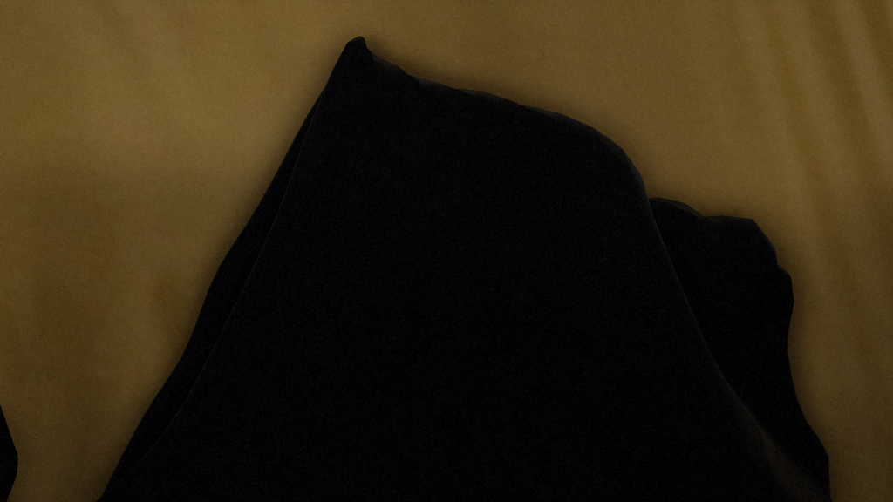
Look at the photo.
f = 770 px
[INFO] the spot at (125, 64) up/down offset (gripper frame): 2.3 cm up
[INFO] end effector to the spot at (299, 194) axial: 2.7 cm
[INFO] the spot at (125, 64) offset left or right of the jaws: 4.9 cm to the left
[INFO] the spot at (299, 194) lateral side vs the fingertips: left
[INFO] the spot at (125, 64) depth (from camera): 10.7 cm
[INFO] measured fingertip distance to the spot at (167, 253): 5.3 cm
